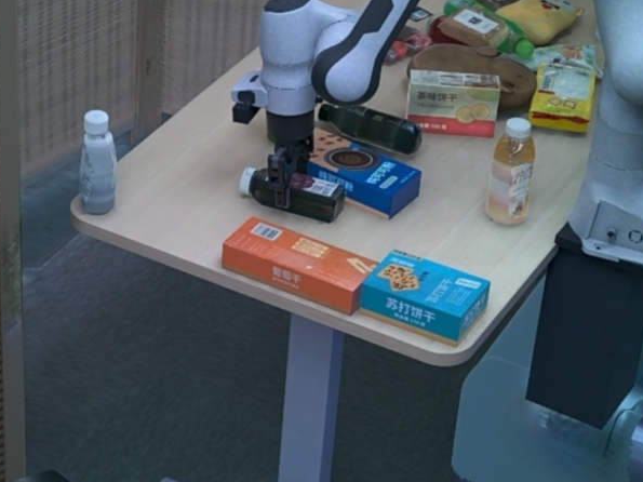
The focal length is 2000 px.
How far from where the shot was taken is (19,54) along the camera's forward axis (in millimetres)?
4270

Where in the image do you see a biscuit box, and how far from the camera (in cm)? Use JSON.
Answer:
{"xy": [457, 106], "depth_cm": 335.6}

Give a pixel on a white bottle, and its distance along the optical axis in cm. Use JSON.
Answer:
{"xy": [95, 155], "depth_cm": 305.2}

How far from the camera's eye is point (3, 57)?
2826mm

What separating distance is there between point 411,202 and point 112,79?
57.68 inches

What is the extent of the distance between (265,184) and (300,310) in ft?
0.86

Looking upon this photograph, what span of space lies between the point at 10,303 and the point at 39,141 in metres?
1.40

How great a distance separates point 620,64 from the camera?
289.0cm

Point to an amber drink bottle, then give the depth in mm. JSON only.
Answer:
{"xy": [500, 209], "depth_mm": 3158}

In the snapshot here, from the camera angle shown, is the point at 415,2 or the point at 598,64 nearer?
the point at 415,2

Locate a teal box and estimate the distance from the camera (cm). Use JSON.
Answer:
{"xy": [447, 298], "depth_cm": 290.7}

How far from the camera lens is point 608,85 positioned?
119.98 inches

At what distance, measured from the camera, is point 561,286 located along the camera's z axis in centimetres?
320.0

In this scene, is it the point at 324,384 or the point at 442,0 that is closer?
the point at 324,384

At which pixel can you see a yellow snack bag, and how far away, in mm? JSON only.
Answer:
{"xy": [560, 90], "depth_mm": 3459}

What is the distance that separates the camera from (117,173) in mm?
3220

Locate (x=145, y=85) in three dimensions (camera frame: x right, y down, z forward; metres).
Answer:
(-0.404, -0.356, 4.585)

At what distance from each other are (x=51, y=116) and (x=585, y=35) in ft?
4.28

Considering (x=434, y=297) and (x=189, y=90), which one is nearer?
(x=434, y=297)

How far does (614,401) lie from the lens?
3.31 meters

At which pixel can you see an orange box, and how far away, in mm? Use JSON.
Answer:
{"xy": [257, 258], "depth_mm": 2981}

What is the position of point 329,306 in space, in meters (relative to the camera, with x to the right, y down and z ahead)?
(0.011, 0.097, 2.959)

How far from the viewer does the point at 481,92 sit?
333.9 cm
